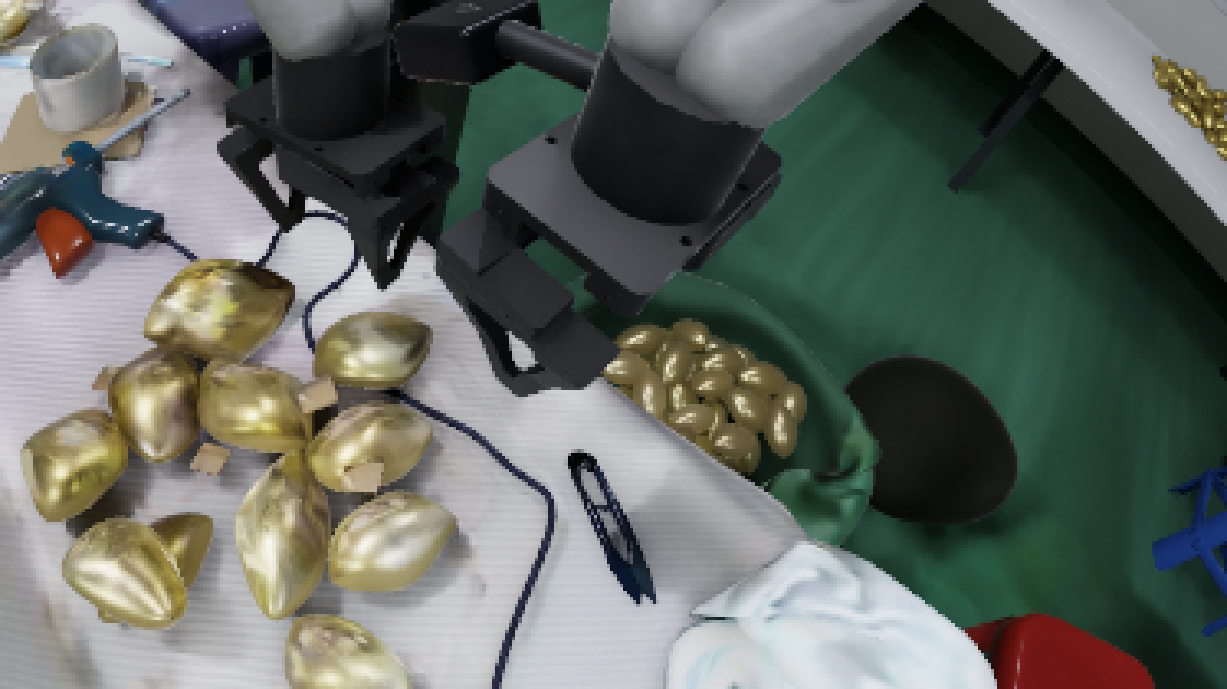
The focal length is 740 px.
* **the gold ornament at <378, 355> grasp width:** 74 millimetres.
